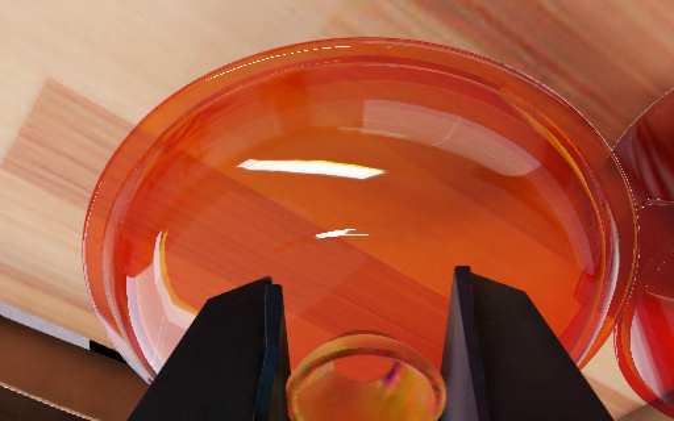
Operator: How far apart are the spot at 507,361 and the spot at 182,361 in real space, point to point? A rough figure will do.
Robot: 0.04 m.
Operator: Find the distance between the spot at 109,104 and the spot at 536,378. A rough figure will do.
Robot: 0.11 m.
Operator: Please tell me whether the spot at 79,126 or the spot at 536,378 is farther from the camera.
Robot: The spot at 79,126.
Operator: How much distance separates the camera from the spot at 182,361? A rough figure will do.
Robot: 0.09 m.
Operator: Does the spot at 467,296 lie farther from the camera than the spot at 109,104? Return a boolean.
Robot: False
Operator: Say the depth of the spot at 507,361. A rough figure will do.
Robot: 0.08 m.
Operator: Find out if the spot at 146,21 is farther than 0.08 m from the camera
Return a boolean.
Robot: True
